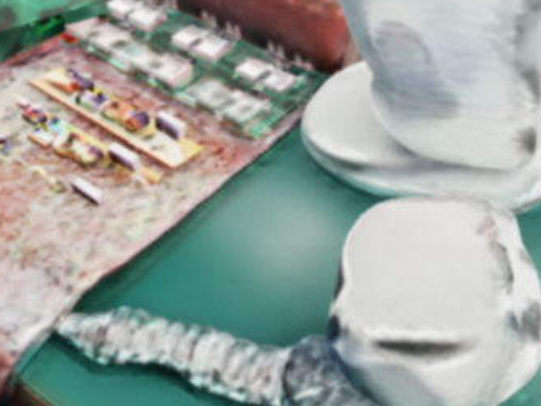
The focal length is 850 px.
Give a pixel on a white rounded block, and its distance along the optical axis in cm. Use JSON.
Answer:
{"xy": [425, 311], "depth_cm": 29.7}

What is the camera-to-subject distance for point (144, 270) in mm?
370

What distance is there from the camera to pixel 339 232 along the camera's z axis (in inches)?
15.70

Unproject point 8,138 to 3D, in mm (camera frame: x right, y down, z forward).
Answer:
(-129, -32, 411)

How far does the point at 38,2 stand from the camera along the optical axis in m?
0.457

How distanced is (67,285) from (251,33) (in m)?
0.202

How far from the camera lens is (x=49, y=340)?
339mm

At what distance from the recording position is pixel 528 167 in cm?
41.4

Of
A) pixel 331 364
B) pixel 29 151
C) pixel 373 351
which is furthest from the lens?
pixel 29 151

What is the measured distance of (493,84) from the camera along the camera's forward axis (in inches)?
13.99

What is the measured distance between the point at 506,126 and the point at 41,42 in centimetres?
24.7

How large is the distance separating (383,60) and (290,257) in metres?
0.095

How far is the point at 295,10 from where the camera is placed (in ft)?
1.523

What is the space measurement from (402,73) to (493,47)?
4.4 centimetres

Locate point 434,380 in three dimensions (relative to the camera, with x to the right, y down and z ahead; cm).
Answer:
(5.7, 6.2, 30.6)

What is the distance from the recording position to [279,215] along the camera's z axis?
0.403 meters

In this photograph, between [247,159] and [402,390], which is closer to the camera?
[402,390]

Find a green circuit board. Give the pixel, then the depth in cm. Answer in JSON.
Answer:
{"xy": [28, 0], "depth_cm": 45.6}

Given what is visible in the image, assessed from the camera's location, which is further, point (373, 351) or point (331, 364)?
point (331, 364)
